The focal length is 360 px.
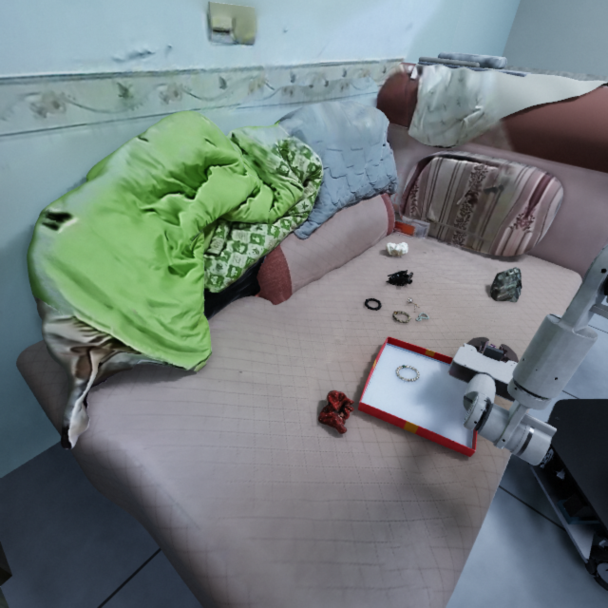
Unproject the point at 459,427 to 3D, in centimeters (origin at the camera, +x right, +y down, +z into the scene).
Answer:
(36.7, 29.1, 84.7)

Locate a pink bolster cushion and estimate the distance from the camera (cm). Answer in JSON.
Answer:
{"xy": [294, 266], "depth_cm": 120.4}

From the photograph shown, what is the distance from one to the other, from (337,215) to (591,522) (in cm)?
118.9

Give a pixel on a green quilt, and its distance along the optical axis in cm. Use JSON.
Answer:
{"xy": [183, 227], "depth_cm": 87.3}

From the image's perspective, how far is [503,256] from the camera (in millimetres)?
1558

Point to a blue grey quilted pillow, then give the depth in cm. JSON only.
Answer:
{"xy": [370, 165], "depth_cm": 140.2}

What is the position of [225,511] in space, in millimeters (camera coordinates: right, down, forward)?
(-146, 387, 668)

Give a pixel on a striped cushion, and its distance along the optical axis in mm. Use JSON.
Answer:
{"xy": [471, 207], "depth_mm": 1496}

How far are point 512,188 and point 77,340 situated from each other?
1537mm

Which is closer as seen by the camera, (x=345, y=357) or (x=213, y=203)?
(x=213, y=203)

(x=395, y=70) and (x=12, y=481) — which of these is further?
(x=395, y=70)

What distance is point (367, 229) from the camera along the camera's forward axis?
4.975ft

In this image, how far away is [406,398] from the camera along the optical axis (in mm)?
902

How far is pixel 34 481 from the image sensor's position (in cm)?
107.1

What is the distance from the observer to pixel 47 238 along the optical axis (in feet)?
2.445

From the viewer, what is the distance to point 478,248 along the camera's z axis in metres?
1.546

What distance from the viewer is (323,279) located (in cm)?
133.2

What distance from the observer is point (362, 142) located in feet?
4.187

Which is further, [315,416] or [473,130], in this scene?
[473,130]

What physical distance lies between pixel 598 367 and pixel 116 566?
197.4 cm

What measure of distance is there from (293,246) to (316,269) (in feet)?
0.477

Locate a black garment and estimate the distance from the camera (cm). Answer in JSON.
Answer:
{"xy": [242, 289], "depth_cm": 113.2}

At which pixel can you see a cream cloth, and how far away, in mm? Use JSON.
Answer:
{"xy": [456, 94], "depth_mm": 1501}
